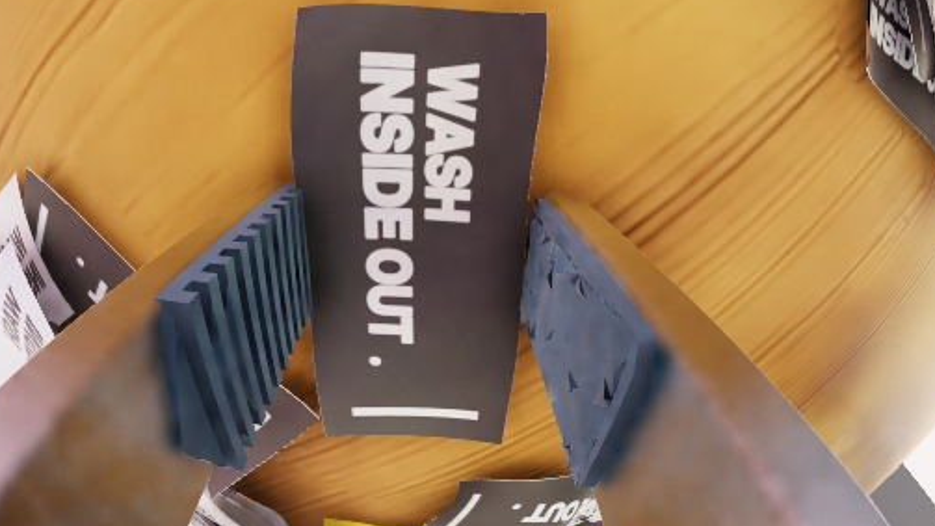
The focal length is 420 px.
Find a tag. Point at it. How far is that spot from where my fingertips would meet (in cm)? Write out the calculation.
Where the fingertips would meet: pixel (415, 252), depth ≈ 7.4 cm
Tag: pixel (415, 116), depth ≈ 6.5 cm
Ahead = object depth - fingertip depth = 6.5 - 7.4 = -0.9 cm
Right of the fingertips ≈ 0.0 cm
Down from the fingertips ≈ -2.2 cm
Straight-line distance = √(ahead² + right² + down²) = √((-0.9)² + 0.0² + (-2.2)²) = 2.4 cm
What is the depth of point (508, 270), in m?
0.072
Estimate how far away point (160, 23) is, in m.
0.062
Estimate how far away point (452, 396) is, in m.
0.083
